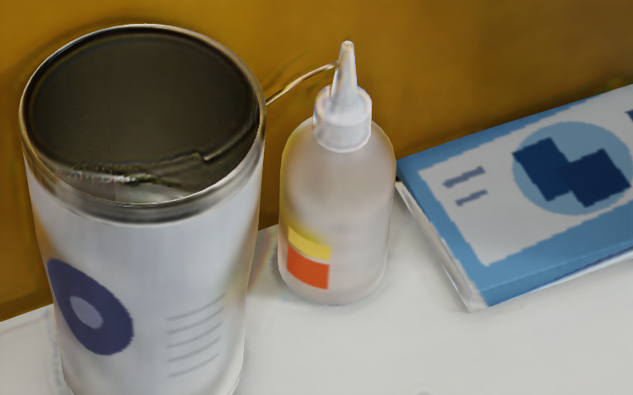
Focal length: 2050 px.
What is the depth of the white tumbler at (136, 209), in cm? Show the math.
Real size ≈ 8.6 cm
Endpoints: (32, 209), (259, 209)
Apparent size = 259 − 32 = 227 px
Distance from the camera = focal length × real size ÷ apparent size = 2050 × 8.6 ÷ 227 = 77.7 cm
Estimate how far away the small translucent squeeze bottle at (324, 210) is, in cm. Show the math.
Real size ≈ 4.9 cm
Endpoints: (279, 207), (391, 215)
Apparent size = √((391 − 279)² + (215 − 207)²) = 112 px
Distance from the camera = focal length × real size ÷ apparent size = 2050 × 4.9 ÷ 112 = 89.7 cm
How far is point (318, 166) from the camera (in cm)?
85.5
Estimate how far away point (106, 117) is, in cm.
82.6
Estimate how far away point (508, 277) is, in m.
0.909
